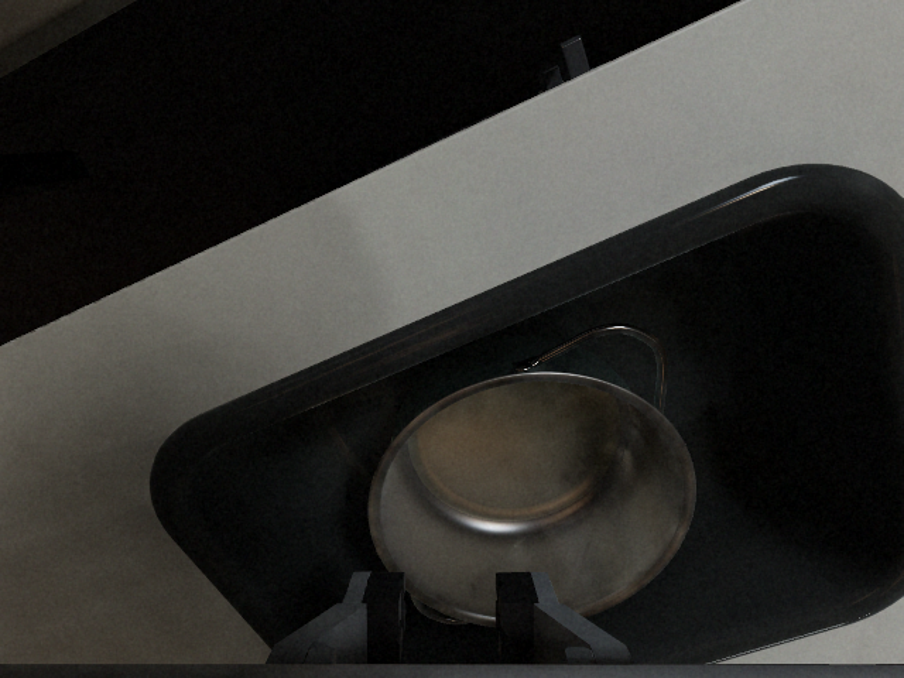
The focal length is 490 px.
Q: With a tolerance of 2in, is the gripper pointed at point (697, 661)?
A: no
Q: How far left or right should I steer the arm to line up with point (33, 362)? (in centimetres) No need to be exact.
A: left by 12cm
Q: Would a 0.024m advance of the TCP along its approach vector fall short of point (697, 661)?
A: yes
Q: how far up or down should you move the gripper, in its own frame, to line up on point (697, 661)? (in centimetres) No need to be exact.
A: down by 6cm
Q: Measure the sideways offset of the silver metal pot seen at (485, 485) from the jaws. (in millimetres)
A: right by 17mm
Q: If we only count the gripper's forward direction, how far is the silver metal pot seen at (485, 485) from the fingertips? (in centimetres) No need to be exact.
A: 10cm
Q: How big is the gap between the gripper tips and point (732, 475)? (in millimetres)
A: 164mm
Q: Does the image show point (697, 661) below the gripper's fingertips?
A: yes
